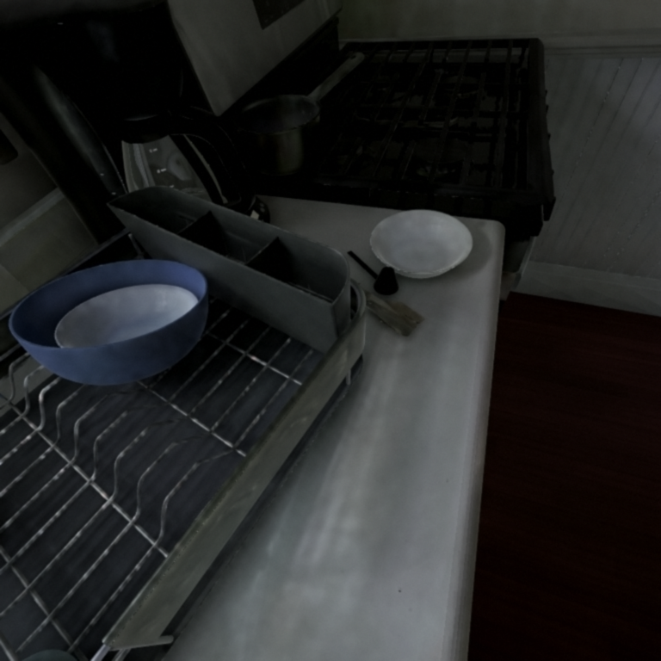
Depth of the black stove grate at pixel (539,132) from the viewer, in centimeters?
66.1 centimetres
Could you estimate how far the small saucepan at pixel (280,121) is from the camera, in centimeters?
69.2 centimetres
Tell me which of the dish rack at pixel (152,599) and the blue bowl at pixel (46,302) sits nearer to the lens.
the dish rack
Which would the camera see as farther away: the white bowl at pixel (411,231) or pixel (549,559)?
pixel (549,559)
